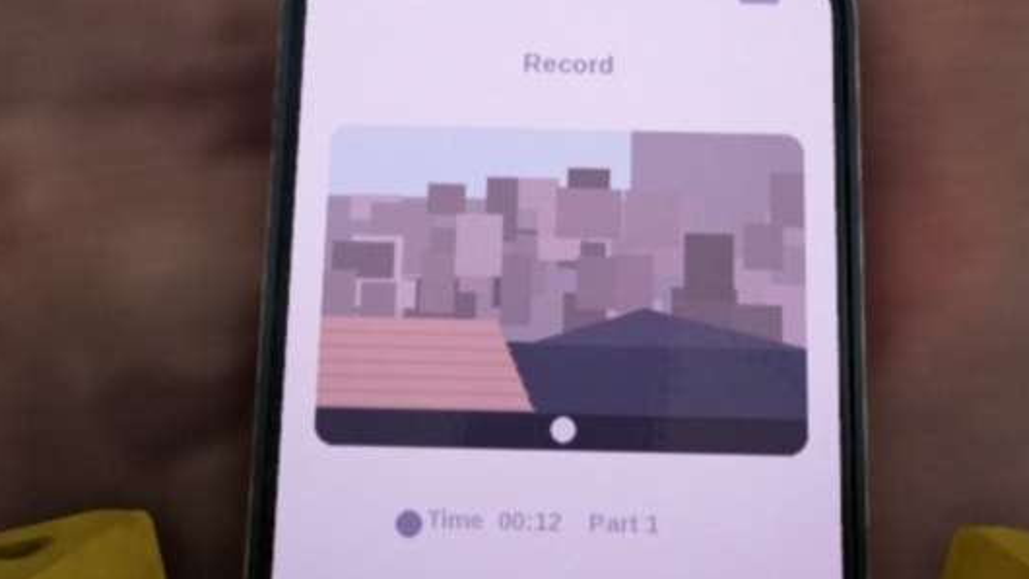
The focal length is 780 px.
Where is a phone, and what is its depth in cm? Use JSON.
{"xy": [499, 177], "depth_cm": 9.8}
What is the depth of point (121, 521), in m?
0.084
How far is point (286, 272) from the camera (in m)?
0.097
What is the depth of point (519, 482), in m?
0.094
